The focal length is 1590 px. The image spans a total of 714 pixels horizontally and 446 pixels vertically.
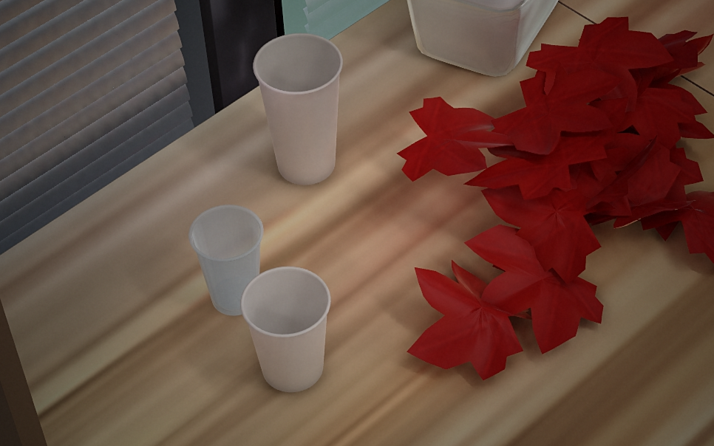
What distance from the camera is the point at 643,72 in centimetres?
142.5

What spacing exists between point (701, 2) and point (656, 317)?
40.4cm

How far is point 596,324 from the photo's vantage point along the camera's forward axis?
1313 millimetres

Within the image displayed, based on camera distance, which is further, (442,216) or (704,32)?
(704,32)

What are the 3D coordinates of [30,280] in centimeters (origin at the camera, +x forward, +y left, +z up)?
(136.6, 27.9, -4.9)

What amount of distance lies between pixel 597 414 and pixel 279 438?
25.0 centimetres

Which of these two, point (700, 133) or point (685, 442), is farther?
point (700, 133)

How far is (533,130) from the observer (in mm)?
1356

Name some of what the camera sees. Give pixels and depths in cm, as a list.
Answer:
- white cup [293,86]: 141.3 cm

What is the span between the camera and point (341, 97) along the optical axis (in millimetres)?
1503

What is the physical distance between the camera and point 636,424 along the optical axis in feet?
4.087

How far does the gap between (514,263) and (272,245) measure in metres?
0.215

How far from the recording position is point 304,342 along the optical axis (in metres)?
1.223

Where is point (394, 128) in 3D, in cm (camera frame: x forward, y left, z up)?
(147.3, -3.4, 8.8)

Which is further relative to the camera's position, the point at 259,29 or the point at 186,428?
the point at 259,29

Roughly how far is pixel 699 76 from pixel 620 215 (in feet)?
0.775

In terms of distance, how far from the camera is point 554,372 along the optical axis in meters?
1.282

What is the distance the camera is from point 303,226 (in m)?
1.396
